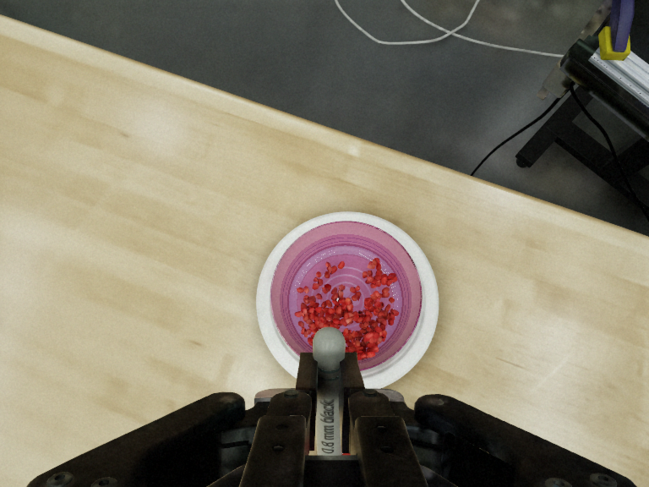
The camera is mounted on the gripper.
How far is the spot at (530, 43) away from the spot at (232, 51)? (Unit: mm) Roughly 886 mm.
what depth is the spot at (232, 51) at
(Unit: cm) Roughly 159.5 cm from the viewpoint.
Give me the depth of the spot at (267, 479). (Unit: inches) Close to 4.1 in.
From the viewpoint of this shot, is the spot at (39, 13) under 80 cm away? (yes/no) No.
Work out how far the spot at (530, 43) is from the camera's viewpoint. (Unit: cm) Maybe 157.5 cm.
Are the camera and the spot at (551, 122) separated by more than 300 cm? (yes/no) No.
